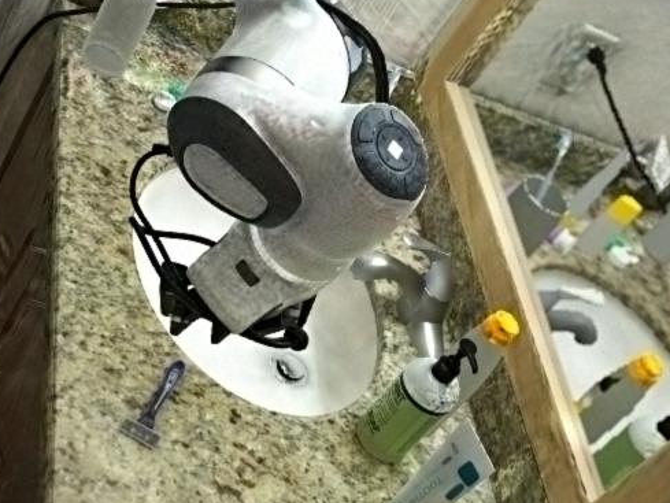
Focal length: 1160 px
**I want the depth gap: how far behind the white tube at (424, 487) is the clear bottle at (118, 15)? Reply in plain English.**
How much farther the clear bottle at (118, 15) is than the white tube at (424, 487) from the camera: 0.31 m.

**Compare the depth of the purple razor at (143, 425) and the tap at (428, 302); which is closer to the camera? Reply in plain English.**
In the depth comparison of the purple razor at (143, 425) and the tap at (428, 302), the closer one is the purple razor.

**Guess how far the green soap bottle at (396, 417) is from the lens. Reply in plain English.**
The depth of the green soap bottle at (396, 417) is 1.29 m.

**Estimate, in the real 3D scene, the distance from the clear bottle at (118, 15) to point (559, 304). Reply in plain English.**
A straight line from the clear bottle at (118, 15) to point (559, 304) would be 0.66 m long.

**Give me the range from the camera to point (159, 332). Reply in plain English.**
From the viewpoint of this photo, point (159, 332) is 1.28 m away.

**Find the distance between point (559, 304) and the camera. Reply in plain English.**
The depth of point (559, 304) is 1.40 m.

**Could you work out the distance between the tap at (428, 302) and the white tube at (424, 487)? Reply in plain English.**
The estimated distance from the white tube at (424, 487) to the tap at (428, 302) is 0.37 m.

